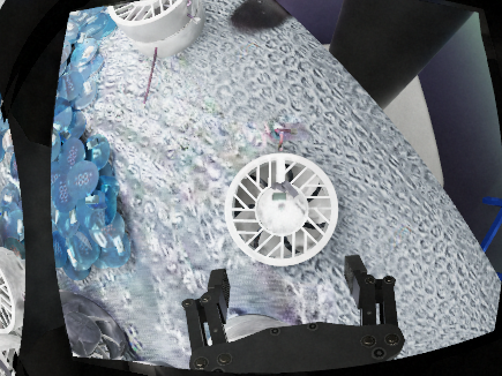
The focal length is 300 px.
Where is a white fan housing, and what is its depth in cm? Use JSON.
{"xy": [281, 204], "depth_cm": 19.9}
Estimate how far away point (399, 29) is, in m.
0.237
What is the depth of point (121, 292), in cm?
20.7
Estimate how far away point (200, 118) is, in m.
0.234
